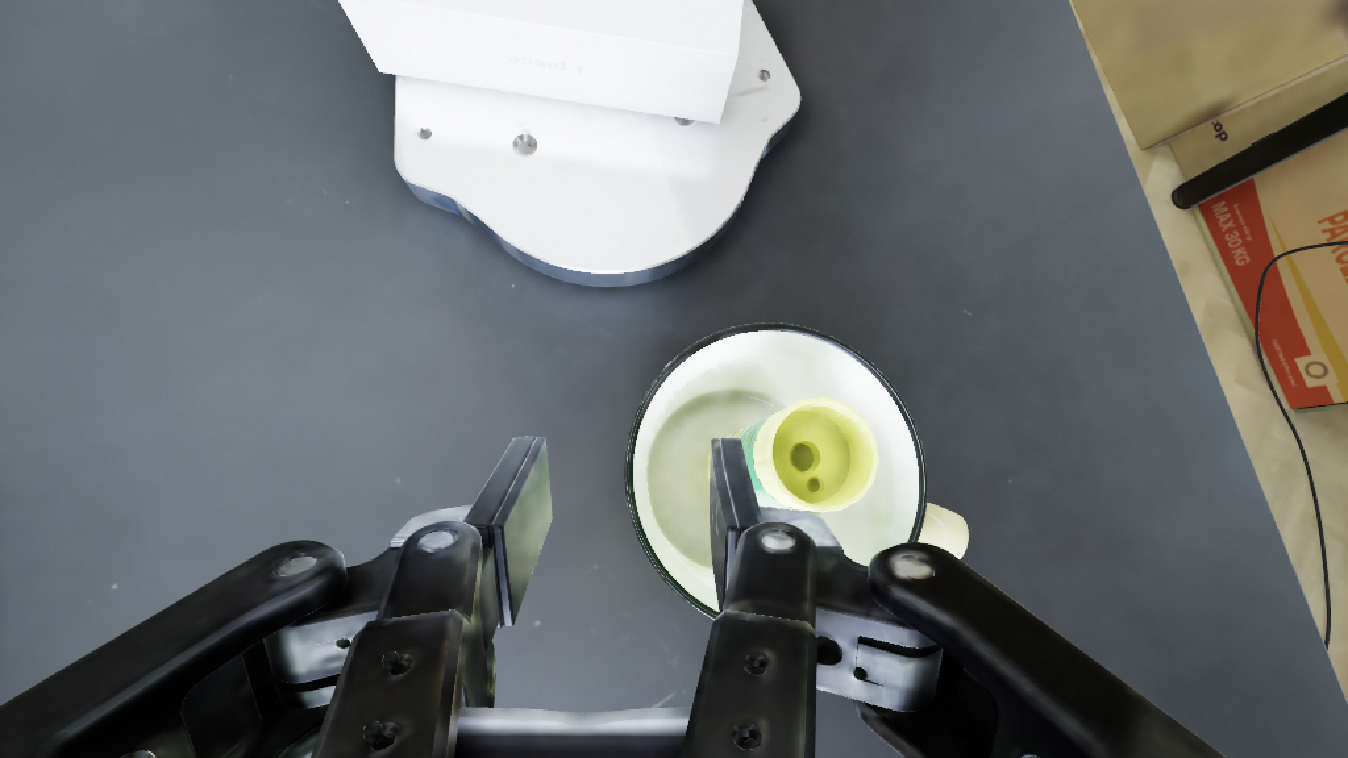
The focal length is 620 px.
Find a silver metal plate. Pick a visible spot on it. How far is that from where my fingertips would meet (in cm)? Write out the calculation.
Where the fingertips would meet: pixel (629, 476), depth ≈ 14.1 cm
Silver metal plate: pixel (583, 192), depth ≈ 27.4 cm
Ahead = object depth - fingertip depth = 27.4 - 14.1 = 13.3 cm
Right of the fingertips ≈ -3.0 cm
Down from the fingertips ≈ -10.5 cm
Straight-line distance = sqrt(ahead^2 + right^2 + down^2) = sqrt(13.3^2 + (-3.0)^2 + (-10.5)^2) = 17.2 cm
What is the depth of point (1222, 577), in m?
0.288
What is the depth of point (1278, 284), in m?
1.083
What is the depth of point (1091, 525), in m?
0.287
